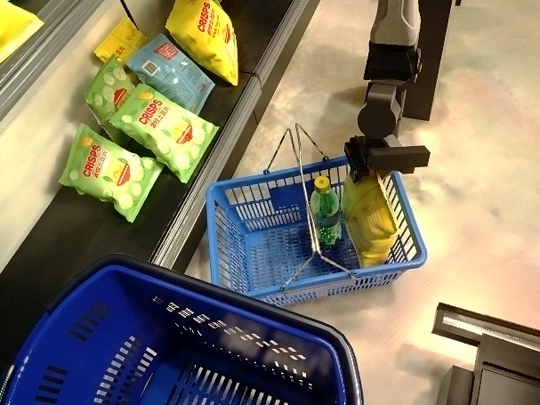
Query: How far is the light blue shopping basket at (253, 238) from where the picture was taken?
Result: Approximately 42.2 inches.
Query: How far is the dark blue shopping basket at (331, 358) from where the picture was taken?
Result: Approximately 20.4 inches.
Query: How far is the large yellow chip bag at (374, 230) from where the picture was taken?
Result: Approximately 30.7 inches.
